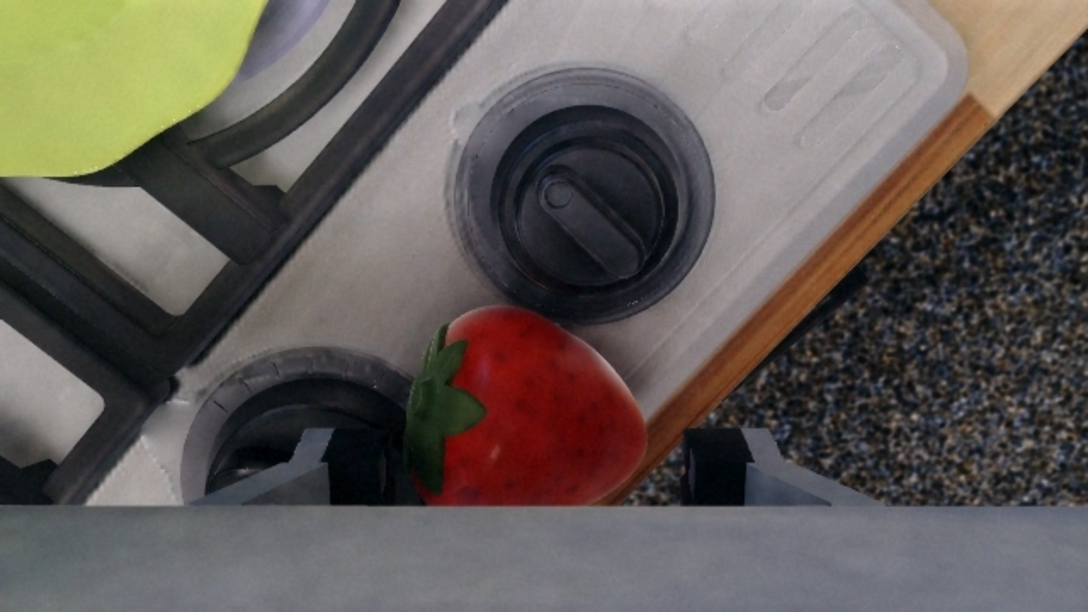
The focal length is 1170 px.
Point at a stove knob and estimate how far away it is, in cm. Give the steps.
Pixel: (583, 220)
Opposite edges: (489, 201), (685, 201)
Apparent size = 685 - 489 = 196 px
Physical size: about 3.6 cm
Depth = focal length * physical size / apparent size = 1170 * 3.6 / 196 = 21.5 cm
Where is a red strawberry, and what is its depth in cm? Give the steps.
Pixel: (580, 441)
Opposite edges: (406, 406), (637, 406)
Apparent size = 637 - 406 = 231 px
Physical size: about 4.2 cm
Depth = focal length * physical size / apparent size = 1170 * 4.2 / 231 = 21.3 cm
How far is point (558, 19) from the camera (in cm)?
21.2
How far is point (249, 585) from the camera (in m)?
0.13
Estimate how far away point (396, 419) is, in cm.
22.7
